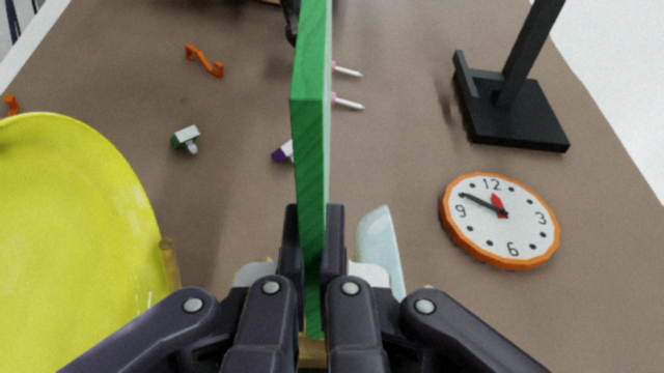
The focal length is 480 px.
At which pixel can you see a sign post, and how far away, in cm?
(524, 119), 64.1 cm

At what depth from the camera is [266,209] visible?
493mm

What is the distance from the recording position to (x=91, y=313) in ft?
0.849

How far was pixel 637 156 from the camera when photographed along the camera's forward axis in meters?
0.656

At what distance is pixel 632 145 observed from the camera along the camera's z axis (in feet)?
2.207

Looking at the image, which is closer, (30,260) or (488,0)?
(30,260)

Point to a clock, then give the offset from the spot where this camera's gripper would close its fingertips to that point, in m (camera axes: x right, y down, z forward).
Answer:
[499,237], offset (0.180, 0.040, 0.333)

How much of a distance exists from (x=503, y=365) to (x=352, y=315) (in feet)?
0.110

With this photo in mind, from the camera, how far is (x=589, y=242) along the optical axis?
53.0 centimetres

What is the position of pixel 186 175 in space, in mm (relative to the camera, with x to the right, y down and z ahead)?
(-155, -12, 508)

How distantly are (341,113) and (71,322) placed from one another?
0.440 metres

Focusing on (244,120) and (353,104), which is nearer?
(244,120)

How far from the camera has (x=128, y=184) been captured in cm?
28.9

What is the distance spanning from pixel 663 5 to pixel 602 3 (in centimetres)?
16.8

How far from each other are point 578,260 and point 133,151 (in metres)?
0.495

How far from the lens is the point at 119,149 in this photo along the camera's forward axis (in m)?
0.520

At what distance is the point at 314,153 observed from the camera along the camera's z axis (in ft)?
0.356

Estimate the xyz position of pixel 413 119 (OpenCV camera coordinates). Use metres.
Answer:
(0.109, -0.089, 0.637)

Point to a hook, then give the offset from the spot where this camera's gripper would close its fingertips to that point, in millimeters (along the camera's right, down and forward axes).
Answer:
(206,65), offset (-161, -174, 473)

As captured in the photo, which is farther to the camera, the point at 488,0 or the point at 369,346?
the point at 488,0
